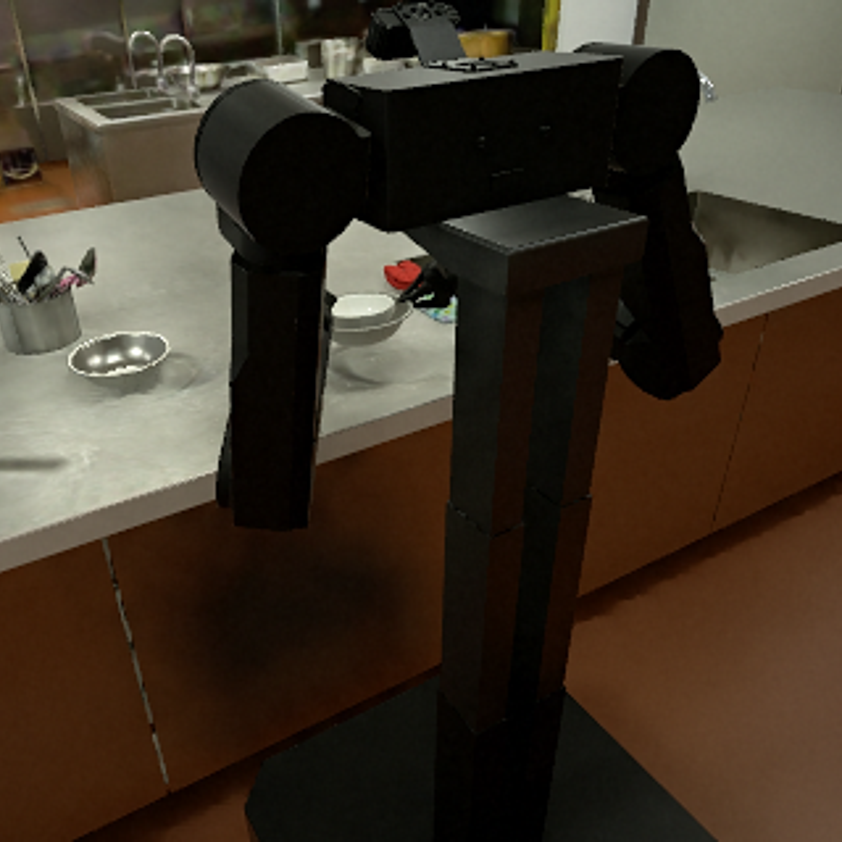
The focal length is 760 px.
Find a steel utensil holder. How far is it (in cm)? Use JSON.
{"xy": [35, 322], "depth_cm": 144.6}
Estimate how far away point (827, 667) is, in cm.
171.7
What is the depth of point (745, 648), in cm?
177.4
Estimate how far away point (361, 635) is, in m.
1.467
